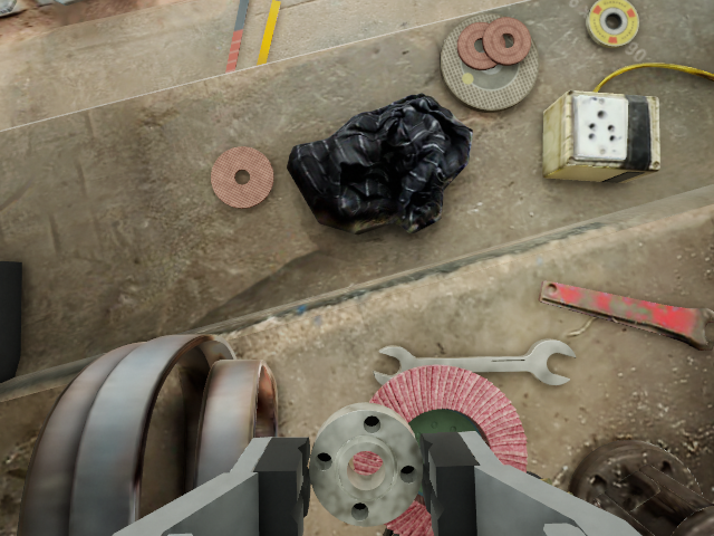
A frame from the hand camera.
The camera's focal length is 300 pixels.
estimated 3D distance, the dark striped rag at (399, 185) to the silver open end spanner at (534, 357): 18.7 cm
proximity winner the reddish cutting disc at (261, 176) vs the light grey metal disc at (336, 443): the light grey metal disc
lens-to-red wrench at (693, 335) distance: 25.9 cm
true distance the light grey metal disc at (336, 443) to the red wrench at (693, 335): 34.7 cm
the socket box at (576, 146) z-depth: 27.1 cm
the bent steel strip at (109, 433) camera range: 13.0 cm
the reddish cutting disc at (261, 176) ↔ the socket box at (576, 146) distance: 29.9 cm
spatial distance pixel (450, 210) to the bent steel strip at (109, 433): 30.1 cm
